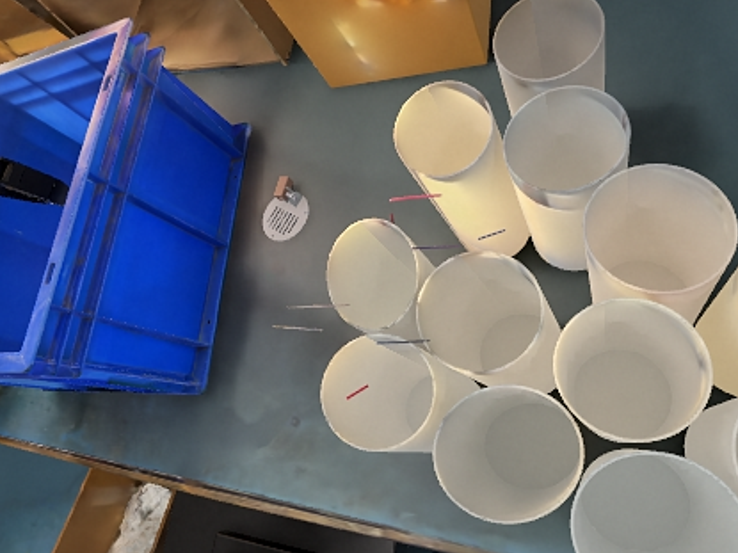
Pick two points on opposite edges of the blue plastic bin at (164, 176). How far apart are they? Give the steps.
Real size: about 40.7 cm
Edge pixels: (28, 387), (89, 32)
Size in pixels = sqrt((89 - 28)^2 + (387 - 32)^2) = 360 px
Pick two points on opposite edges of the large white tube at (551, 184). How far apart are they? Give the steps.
Real size: about 13.8 cm
Edge pixels: (531, 237), (590, 87)
Size in pixels = sqrt((590 - 531)^2 + (237 - 87)^2) = 161 px
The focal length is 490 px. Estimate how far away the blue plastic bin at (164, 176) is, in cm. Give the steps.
Depth = focal length * real size / size in pixels = 490 * 40.7 / 360 = 55.4 cm
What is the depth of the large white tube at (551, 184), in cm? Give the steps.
Depth = focal length * real size / size in pixels = 490 * 13.8 / 161 = 42.0 cm
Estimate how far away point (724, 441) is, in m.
0.274
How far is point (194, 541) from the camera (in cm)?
111.2
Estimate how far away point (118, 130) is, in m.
0.530
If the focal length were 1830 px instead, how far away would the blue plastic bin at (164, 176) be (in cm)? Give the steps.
Depth = focal length * real size / size in pixels = 1830 * 40.7 / 360 = 206.9 cm
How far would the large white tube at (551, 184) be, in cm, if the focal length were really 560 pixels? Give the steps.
Depth = focal length * real size / size in pixels = 560 * 13.8 / 161 = 48.0 cm
